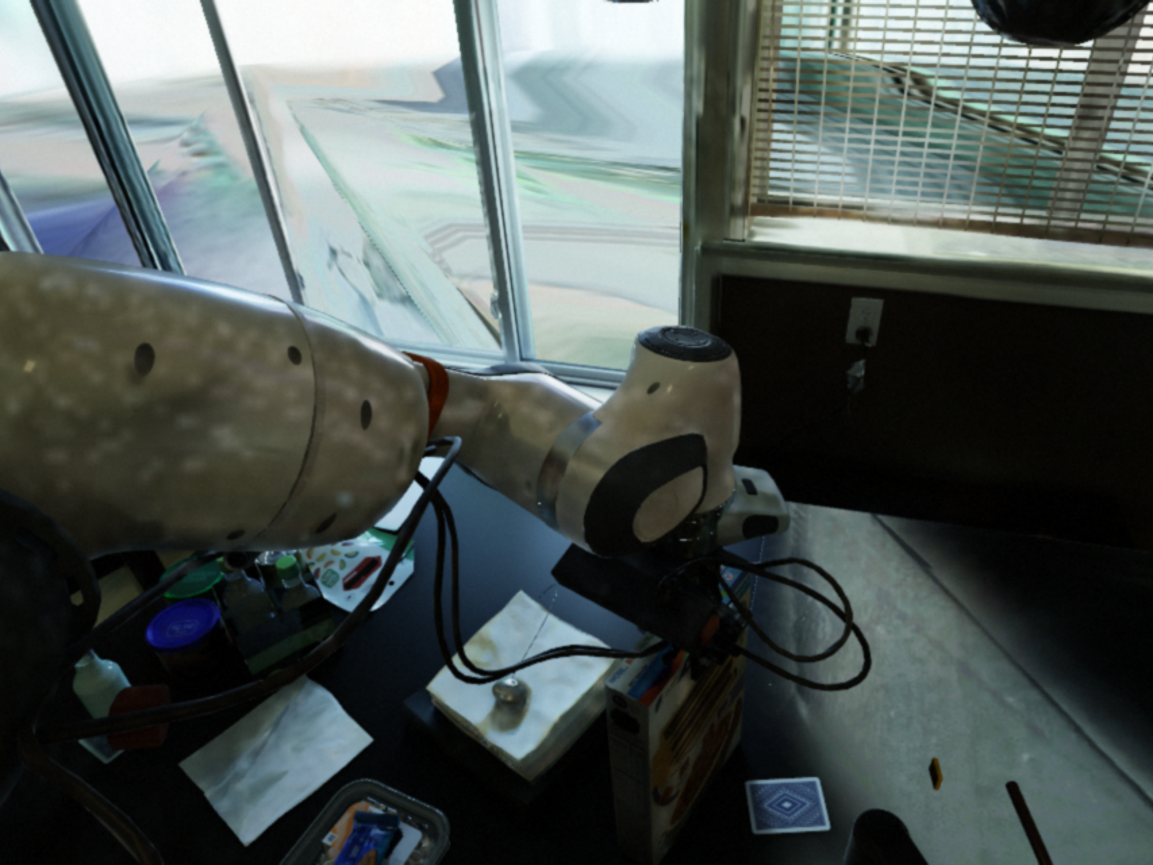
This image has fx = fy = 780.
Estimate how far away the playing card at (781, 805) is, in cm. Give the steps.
Real size ~ 8.8 cm
Edge pixels: (749, 807), (824, 803)
Size in pixels = sqrt((824 - 749)**2 + (807 - 803)**2) = 75 px
Depth = focal length * real size / size in pixels = 780 * 8.8 / 75 = 91.5 cm
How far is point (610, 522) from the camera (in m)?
0.495
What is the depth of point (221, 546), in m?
0.307
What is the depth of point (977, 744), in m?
0.960
